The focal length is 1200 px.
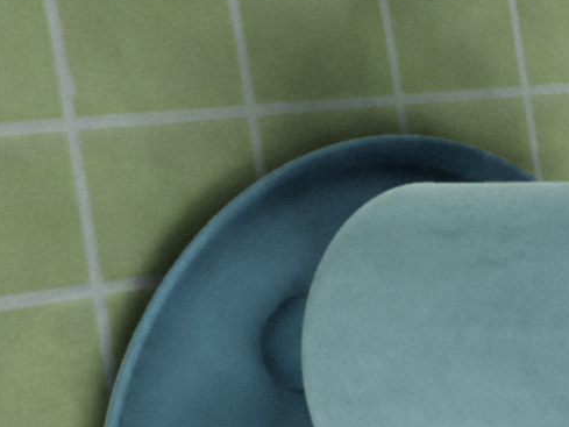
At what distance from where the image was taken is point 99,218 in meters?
0.29

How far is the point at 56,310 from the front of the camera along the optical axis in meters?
0.29

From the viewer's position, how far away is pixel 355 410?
9.20 inches

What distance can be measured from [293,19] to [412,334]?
0.13 metres

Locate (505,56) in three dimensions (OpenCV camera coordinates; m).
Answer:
(0.067, -0.048, 0.360)

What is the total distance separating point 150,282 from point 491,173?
107 millimetres

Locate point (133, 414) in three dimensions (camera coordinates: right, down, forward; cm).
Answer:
(-3.5, 4.7, 28.9)

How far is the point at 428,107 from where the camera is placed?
13.53 inches

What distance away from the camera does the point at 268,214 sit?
1.023 ft

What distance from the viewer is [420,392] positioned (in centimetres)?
22.0

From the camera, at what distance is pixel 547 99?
1.202 feet

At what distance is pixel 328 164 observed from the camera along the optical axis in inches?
12.59

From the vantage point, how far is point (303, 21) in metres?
0.33

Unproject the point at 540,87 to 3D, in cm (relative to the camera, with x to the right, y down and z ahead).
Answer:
(7.9, -3.9, 36.6)
